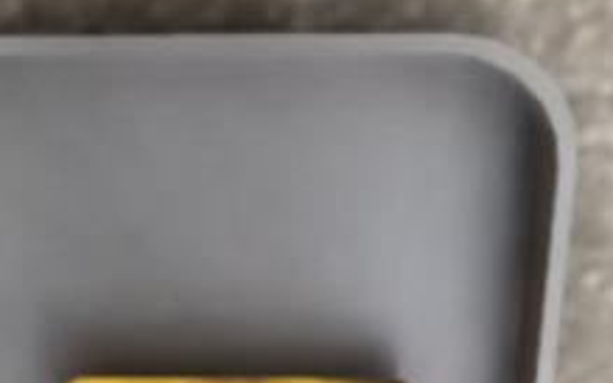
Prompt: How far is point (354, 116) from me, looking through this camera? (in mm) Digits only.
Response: 104

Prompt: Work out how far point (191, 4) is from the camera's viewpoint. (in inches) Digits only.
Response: 4.1

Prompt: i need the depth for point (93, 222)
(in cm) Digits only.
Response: 10.3

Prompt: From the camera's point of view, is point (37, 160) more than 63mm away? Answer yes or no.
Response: Yes.

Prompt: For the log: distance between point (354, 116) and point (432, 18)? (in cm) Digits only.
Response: 1.7

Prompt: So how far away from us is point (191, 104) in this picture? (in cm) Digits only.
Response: 10.1

